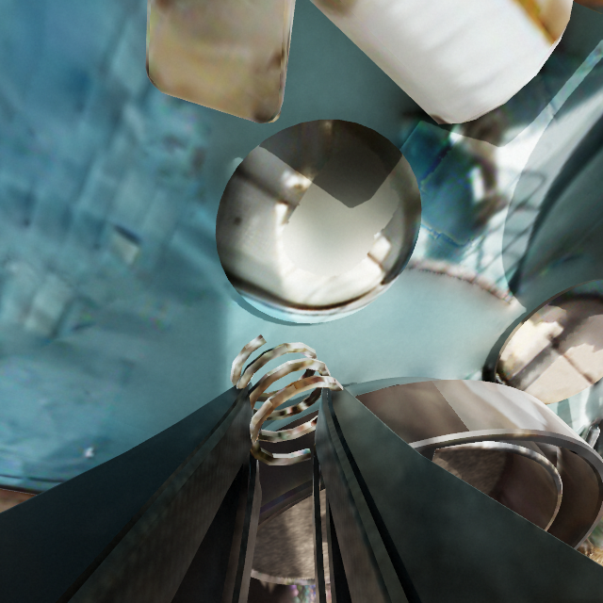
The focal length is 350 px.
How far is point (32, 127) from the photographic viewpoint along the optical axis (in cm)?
8.7

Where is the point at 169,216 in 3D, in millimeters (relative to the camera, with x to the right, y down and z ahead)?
(-40, -26, 104)

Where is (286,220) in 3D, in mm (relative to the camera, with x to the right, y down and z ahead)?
(-5, -25, 108)

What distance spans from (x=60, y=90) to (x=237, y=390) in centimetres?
8.4

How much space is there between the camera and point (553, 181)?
0.123 m

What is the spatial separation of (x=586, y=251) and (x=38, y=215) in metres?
0.196

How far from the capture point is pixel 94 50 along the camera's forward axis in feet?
0.269

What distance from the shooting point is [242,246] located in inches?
4.29

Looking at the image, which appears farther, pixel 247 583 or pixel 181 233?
pixel 181 233

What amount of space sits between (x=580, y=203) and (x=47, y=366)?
202 mm

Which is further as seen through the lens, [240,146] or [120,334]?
[120,334]

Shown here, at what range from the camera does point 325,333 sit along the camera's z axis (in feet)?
0.455

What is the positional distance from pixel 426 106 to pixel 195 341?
10.3cm

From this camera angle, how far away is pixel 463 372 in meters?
0.167

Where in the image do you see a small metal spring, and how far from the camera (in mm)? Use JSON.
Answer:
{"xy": [305, 364], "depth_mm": 66}

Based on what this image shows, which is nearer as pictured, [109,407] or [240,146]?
[240,146]

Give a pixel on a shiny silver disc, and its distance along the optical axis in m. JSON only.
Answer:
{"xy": [322, 259], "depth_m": 0.117}

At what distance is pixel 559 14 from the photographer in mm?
66

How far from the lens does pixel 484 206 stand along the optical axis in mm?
123
